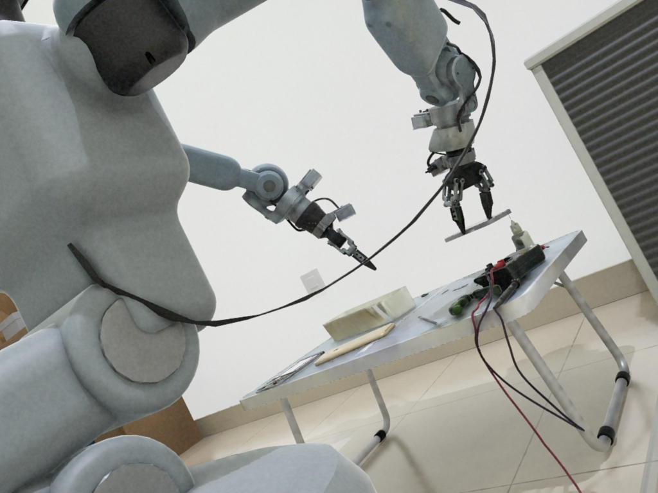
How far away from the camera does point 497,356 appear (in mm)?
1465

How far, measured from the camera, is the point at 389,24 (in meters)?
0.833

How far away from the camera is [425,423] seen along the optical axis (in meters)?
1.242

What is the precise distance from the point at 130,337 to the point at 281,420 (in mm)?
1555

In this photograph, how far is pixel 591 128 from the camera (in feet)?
3.302

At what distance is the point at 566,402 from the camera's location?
752mm

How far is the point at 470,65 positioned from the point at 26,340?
0.806 m

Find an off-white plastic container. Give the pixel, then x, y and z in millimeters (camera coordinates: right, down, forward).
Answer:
[377,310], at (95, 125, 1072)

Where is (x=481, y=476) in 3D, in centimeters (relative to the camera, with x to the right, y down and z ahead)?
(24.5, 37.0, 87.8)

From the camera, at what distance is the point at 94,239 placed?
1.907ft

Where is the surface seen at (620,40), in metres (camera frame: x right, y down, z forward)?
(0.507, -0.360, 0.951)

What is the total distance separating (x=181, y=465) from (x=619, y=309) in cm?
117.2

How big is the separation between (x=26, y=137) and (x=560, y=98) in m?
0.891

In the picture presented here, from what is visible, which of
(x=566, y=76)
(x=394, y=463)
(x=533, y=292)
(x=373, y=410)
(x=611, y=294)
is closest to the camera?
(x=533, y=292)

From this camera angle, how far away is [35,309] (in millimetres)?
643

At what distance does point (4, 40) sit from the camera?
21.54 inches

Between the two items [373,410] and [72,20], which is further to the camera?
[373,410]

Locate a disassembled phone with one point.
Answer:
(280, 381)

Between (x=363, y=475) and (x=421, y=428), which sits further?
(x=421, y=428)
